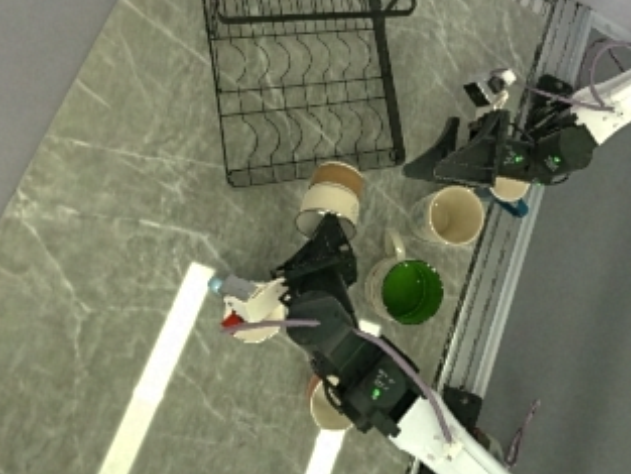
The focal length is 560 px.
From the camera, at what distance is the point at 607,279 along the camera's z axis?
40.90 inches

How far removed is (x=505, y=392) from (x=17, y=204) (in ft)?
2.729

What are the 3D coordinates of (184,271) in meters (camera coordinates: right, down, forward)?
(-0.189, 0.046, 0.940)

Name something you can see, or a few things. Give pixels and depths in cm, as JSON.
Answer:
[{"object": "cream cup", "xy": [345, 184], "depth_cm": 71.6}, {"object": "beige cup", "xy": [446, 206], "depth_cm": 97.4}]

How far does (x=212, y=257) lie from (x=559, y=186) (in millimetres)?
644

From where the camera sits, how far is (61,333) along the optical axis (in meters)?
0.919

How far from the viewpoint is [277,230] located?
3.143ft

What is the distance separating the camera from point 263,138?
3.136 feet

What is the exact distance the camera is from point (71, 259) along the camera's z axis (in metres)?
0.921

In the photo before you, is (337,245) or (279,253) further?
(279,253)

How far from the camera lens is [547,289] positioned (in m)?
1.019

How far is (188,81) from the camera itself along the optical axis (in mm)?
942

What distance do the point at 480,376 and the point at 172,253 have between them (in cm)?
55.8

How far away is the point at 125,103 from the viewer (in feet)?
3.052

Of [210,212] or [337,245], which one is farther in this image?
[210,212]

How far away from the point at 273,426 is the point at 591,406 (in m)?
0.585

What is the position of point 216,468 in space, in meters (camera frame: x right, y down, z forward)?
(-0.132, 0.339, 0.945)

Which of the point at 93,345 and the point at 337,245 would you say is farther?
the point at 93,345
